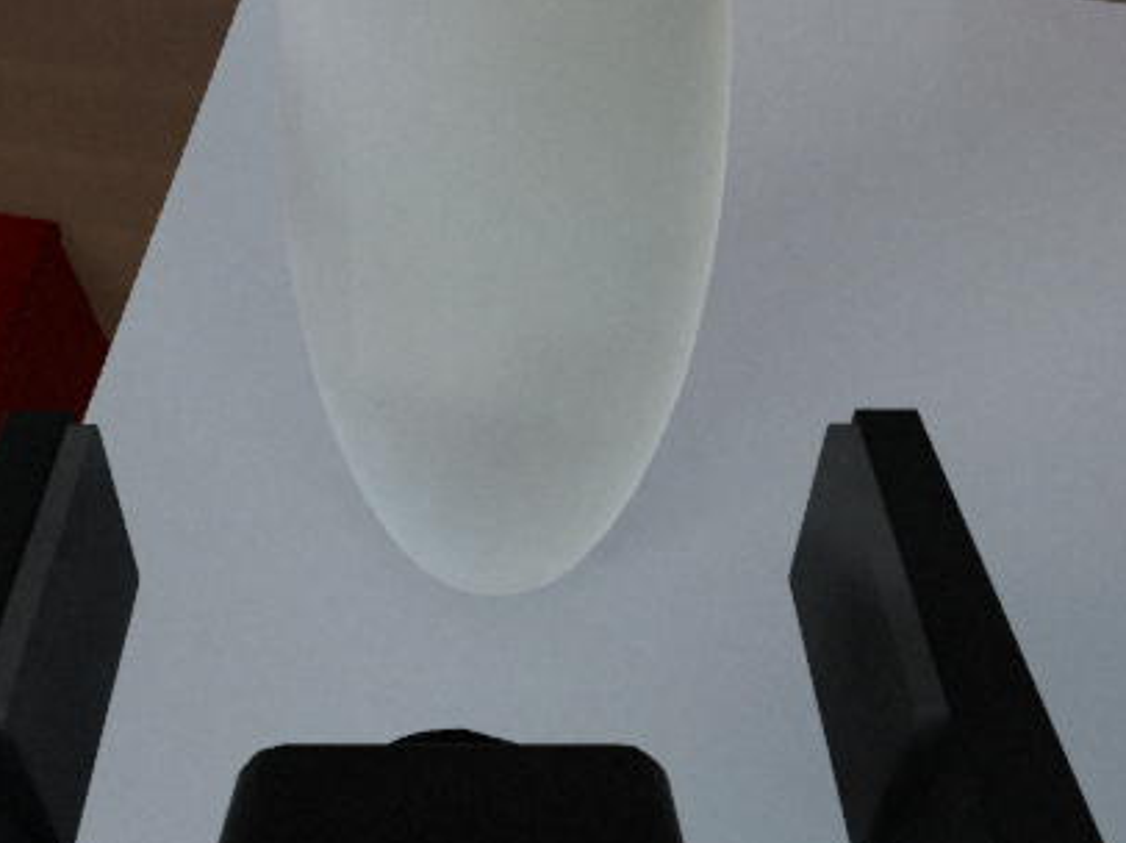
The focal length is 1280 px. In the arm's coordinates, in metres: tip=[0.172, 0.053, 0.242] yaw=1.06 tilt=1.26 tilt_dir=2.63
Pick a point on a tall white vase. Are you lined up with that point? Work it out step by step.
Tall white vase: pixel (536, 361)
Where the gripper would land, going straight down: (472, 796)
Offset right in the picture ≈ 0.011 m
Offset up in the picture ≈ 0.038 m
Picture right, in the arm's axes = (cos(yaw), sin(yaw)) = (cos(1.06), sin(1.06)) = (0.489, 0.872)
Picture up, in the arm's axes = (-sin(yaw), cos(yaw)) = (-0.872, 0.489)
Move = offset right · picture right + offset up · picture up = 0.011 · (0.489, 0.872) + 0.038 · (-0.872, 0.489) = (-0.028, 0.028) m
Target = tip + move = (0.172, 0.053) + (-0.028, 0.028) = (0.144, 0.081) m
Length of the move = √((-0.028)² + 0.028²) = 0.040 m
Lined up (within 0.02 m)? 0.040 ≥ 0.02, so no
